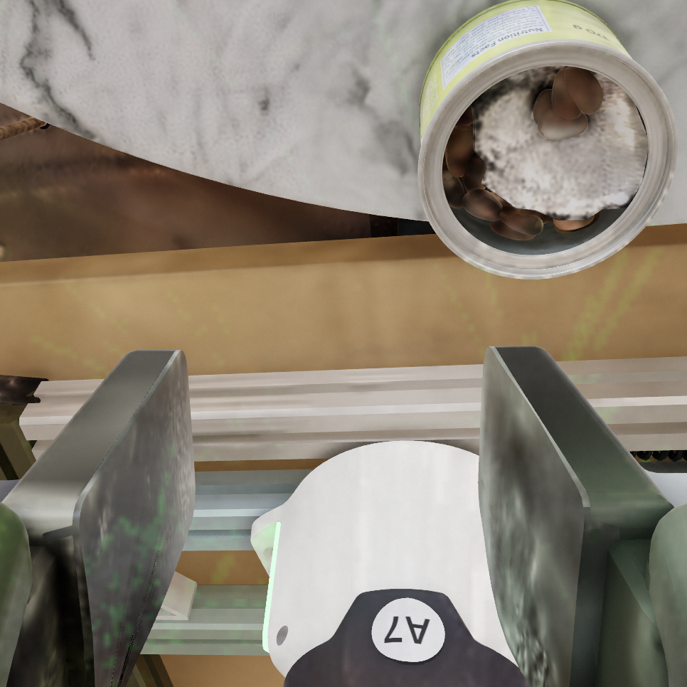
Input: Using depth, how far is the yellow-green tub located at (494, 58) from the brown nut located at (483, 205)?
Output: Approx. 2.5 inches.
Input: farther from camera: the yellow-green tub located at (494, 58) or the brown nut located at (483, 205)?
Output: The brown nut.
Input: Report the depth value at the surface at (318, 22).
Output: Approx. 11.7 inches.
Input: For this image, determine the depth of the surface at (550, 58).
Output: Approx. 9.5 inches.
